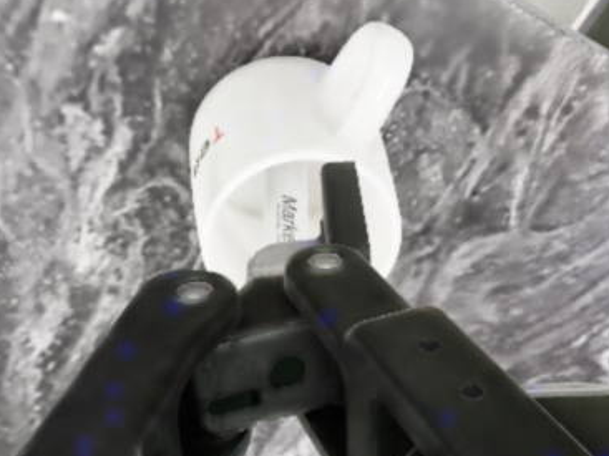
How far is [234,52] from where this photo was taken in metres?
0.445

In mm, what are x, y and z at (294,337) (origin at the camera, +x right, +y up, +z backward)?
(-1, -15, -120)

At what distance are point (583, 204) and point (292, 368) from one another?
0.426 meters

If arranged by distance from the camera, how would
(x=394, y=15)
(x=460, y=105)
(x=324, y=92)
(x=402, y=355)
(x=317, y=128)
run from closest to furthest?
(x=402, y=355) < (x=317, y=128) < (x=324, y=92) < (x=394, y=15) < (x=460, y=105)

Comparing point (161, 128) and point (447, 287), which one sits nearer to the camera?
point (161, 128)

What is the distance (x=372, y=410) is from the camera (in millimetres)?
102

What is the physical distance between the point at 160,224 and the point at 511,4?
22.3 centimetres

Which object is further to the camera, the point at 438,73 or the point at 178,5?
the point at 438,73

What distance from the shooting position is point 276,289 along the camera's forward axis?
5.06 inches

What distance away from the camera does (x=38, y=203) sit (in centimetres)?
47.8

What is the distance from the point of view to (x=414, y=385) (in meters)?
0.091

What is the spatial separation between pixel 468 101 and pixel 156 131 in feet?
0.552

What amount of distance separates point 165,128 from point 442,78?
14.9 cm

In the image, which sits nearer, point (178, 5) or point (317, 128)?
point (317, 128)

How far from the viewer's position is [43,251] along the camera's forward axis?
49.4 cm

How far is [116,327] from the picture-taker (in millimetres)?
111

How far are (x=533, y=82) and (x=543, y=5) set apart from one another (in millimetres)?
1072

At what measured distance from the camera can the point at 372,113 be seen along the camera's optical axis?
369mm

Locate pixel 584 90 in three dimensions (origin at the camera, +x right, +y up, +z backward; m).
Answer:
(0.153, 0.075, -0.476)

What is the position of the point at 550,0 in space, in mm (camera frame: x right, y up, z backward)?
(411, 381, -1460)

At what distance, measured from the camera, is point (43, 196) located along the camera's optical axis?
1.564ft

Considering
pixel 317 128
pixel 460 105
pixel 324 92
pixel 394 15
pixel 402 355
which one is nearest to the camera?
pixel 402 355

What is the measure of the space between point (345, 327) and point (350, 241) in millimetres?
28
